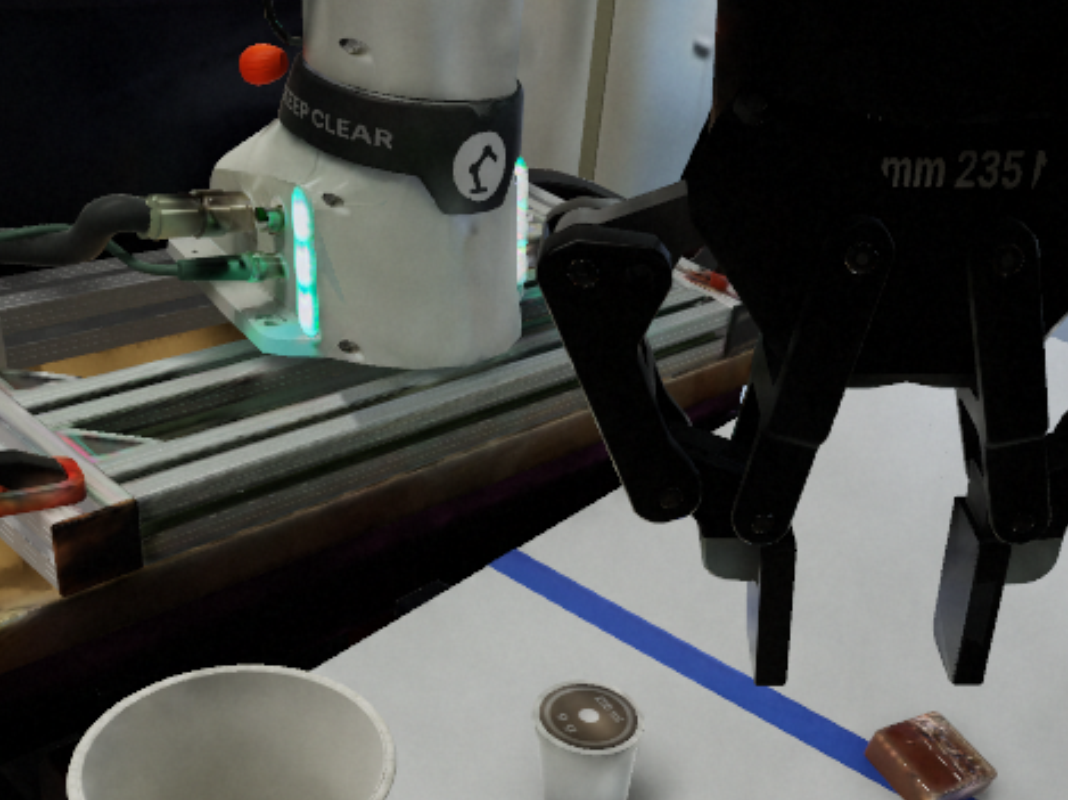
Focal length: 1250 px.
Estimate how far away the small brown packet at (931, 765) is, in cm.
57.0
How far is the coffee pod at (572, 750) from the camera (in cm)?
51.0
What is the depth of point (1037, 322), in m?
0.222
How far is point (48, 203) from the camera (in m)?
0.731
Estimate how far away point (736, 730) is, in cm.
59.1
